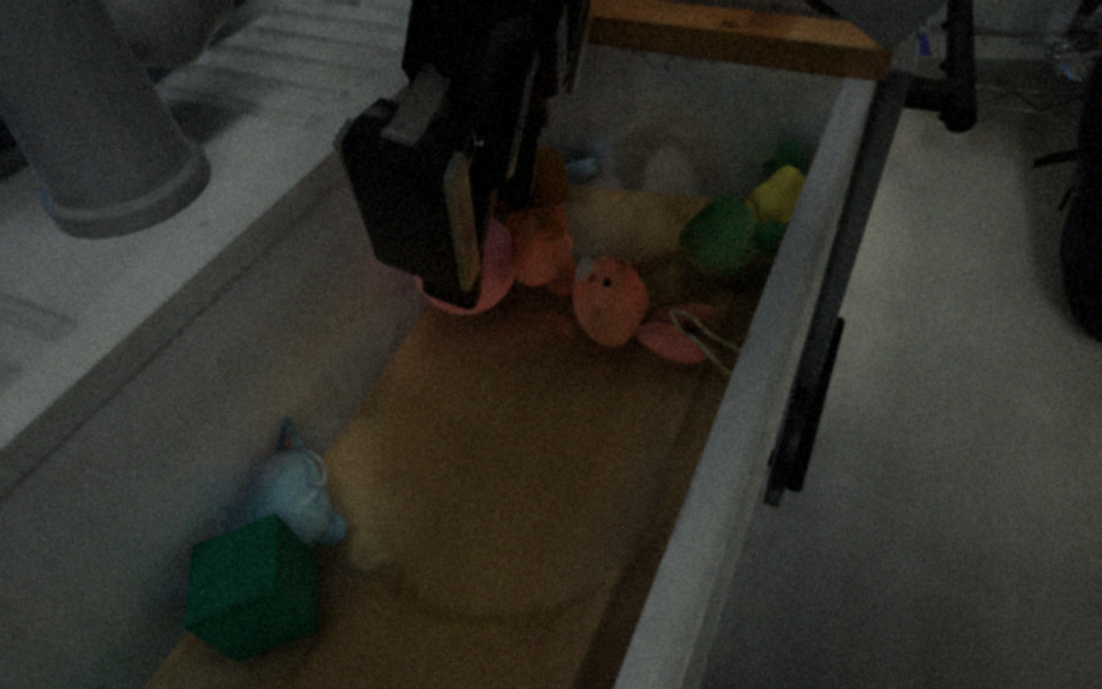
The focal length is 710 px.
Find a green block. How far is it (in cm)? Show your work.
Pixel: (240, 570)
Opposite edges: (185, 615), (316, 564)
Apparent size = √((316 − 185)² + (615 − 564)²) = 141 px
Real size ≈ 4.3 cm
Depth = focal length × real size ÷ apparent size = 710 × 4.3 ÷ 141 = 21.7 cm
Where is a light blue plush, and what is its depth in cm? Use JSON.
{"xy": [290, 495], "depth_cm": 24.3}
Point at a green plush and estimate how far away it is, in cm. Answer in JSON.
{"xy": [731, 221], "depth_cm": 27.3}
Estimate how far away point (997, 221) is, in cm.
103.3
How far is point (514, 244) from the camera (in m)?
0.298
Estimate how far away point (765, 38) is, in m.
0.273
